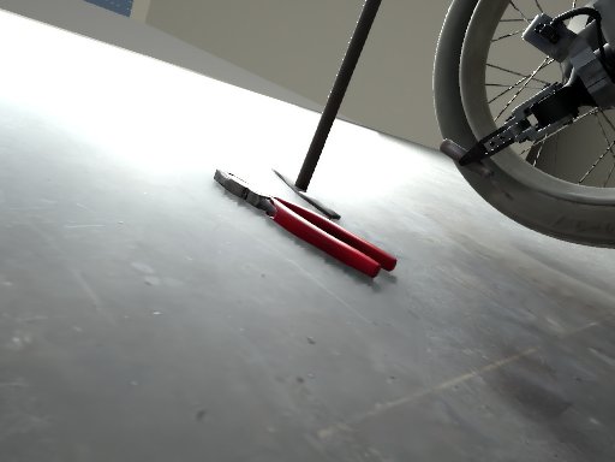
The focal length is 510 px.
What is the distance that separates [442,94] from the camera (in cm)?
85.1

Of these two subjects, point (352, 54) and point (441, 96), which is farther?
point (441, 96)

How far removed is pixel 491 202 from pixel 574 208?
0.122 meters

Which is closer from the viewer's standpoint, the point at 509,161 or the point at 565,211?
the point at 565,211

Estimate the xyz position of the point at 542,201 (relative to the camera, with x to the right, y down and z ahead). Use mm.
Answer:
(345, -43, 748)

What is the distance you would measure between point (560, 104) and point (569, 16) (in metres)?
0.077

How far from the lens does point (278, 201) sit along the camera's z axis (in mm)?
544

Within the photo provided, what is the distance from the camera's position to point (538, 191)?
755 mm

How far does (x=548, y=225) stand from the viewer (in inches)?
29.39

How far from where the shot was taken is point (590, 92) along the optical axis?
17.96 inches

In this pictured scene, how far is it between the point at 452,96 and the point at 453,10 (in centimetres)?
14.6

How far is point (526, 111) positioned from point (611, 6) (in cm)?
10.8

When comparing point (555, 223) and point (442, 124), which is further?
point (442, 124)

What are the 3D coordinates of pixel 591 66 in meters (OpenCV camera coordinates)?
(0.255, -0.147, 0.457)

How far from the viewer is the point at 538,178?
2.519ft

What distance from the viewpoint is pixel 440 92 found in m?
0.855

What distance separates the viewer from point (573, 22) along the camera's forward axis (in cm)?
72.0
